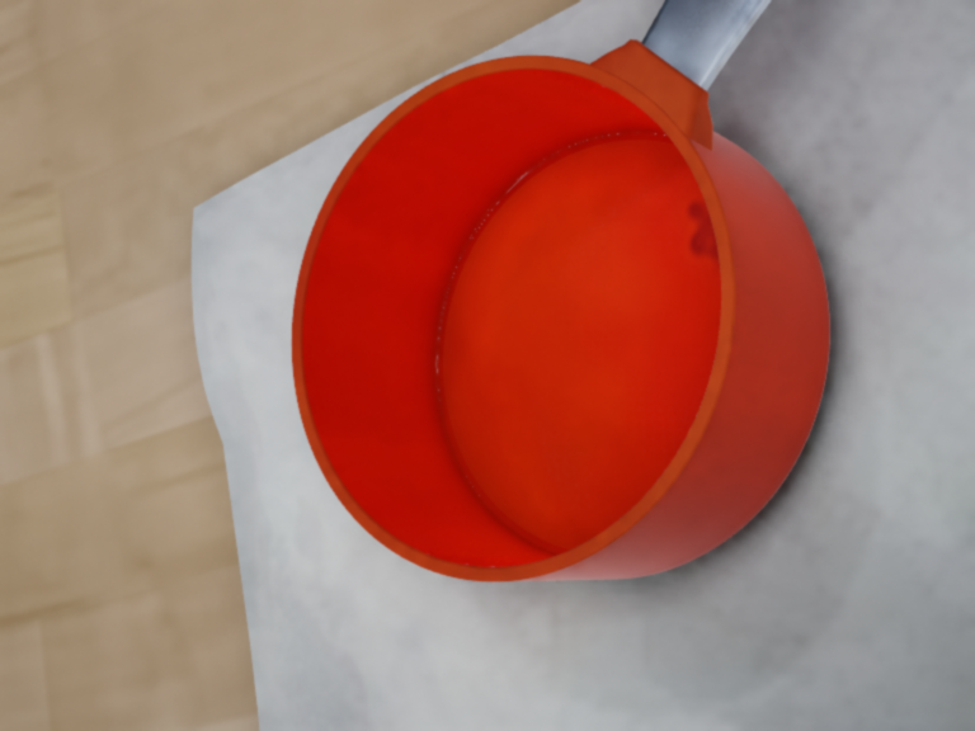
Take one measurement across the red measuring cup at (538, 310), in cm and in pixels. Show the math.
True span: about 7.8 cm
Edge pixels: (292, 357), (818, 257)
Apparent span = sqrt((818 - 292)^2 + (357 - 257)^2) = 535 px
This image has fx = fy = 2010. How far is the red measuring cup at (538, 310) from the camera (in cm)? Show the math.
Depth = focal length * true span / apparent span = 2010 * 7.8 / 535 = 29.3 cm
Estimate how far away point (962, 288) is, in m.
0.28
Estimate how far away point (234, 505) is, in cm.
34.5
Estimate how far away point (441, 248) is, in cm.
31.6
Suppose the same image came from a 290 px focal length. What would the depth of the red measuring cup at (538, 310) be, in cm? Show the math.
Depth = focal length * true span / apparent span = 290 * 7.8 / 535 = 4.2 cm
